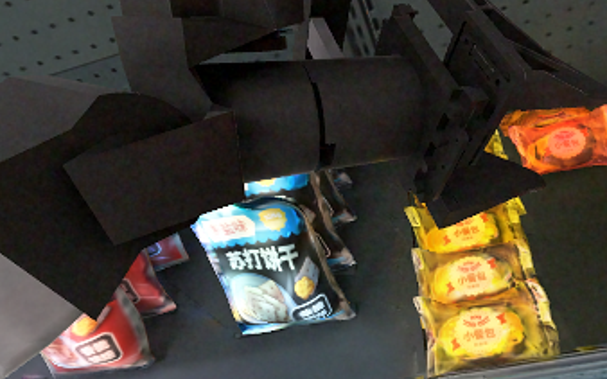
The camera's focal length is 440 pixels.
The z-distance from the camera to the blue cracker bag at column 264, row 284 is 0.440 metres.
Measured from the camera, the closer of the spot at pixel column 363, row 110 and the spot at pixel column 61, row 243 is the spot at pixel column 61, row 243.
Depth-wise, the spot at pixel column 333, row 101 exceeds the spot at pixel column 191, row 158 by 0.043 metres.
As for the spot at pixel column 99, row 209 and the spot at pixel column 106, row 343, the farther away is the spot at pixel column 106, row 343.
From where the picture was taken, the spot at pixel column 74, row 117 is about 0.142 metres away.
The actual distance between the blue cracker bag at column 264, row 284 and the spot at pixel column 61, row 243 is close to 0.306 metres.
